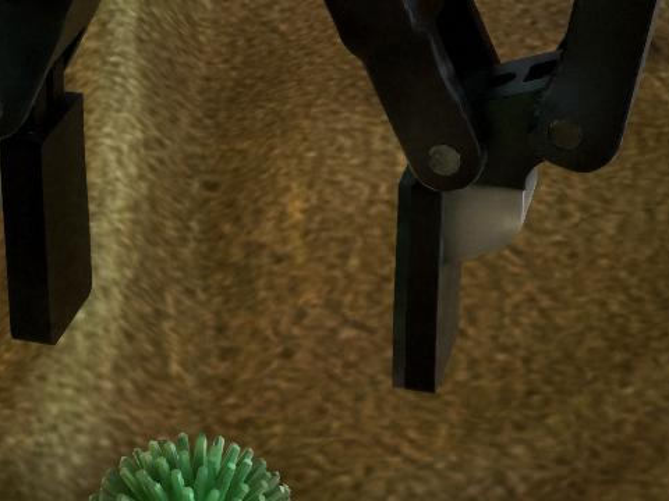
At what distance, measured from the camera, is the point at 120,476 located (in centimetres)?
43.9

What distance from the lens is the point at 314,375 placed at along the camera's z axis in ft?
1.63

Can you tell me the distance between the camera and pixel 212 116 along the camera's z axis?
1.877 feet

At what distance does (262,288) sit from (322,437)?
0.05 meters

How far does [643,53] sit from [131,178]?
19.9 centimetres

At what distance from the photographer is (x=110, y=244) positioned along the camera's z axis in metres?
0.52

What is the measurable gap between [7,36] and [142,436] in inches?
4.76

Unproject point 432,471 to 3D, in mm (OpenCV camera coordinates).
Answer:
(19, 42, 468)

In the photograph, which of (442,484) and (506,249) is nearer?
(442,484)

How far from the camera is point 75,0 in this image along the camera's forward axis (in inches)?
14.84

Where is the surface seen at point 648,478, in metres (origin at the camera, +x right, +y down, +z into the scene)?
(0.059, 0.042, 0.463)

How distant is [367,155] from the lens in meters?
0.55

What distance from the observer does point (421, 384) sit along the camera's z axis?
0.40 m

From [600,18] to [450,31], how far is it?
0.122 ft

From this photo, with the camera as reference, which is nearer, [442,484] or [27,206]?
[27,206]

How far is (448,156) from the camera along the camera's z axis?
37.4 cm

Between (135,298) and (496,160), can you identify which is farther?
(135,298)

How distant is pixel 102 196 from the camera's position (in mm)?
528

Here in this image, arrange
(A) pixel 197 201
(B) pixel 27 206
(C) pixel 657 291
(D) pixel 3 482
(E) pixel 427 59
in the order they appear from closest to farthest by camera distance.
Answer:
(E) pixel 427 59, (B) pixel 27 206, (D) pixel 3 482, (C) pixel 657 291, (A) pixel 197 201

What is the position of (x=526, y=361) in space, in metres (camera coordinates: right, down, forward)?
(0.038, 0.022, 0.493)

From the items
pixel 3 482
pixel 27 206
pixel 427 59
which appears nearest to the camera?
pixel 427 59

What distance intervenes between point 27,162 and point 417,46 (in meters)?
0.07

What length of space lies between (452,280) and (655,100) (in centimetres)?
17.2
